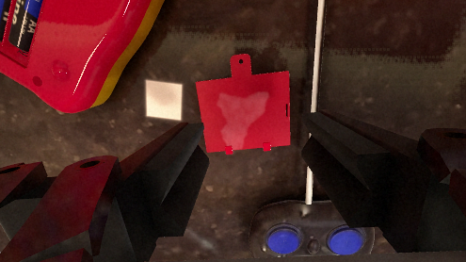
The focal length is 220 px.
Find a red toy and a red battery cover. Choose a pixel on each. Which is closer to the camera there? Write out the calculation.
Red toy: at (73, 47), depth ≈ 10.7 cm
Red battery cover: at (256, 114), depth ≈ 14.2 cm
Compare the depths: 10.7 < 14.2
Answer: red toy
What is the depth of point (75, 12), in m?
0.102
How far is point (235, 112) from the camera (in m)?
0.142
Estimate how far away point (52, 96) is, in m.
0.117
